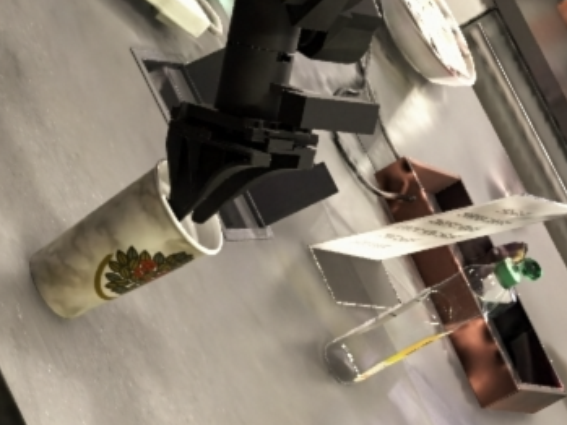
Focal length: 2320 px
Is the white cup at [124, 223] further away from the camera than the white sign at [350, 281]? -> nope
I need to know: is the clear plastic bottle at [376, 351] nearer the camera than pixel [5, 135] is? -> nope
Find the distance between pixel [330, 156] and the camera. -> about 2.81 meters
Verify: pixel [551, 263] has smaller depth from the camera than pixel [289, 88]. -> nope
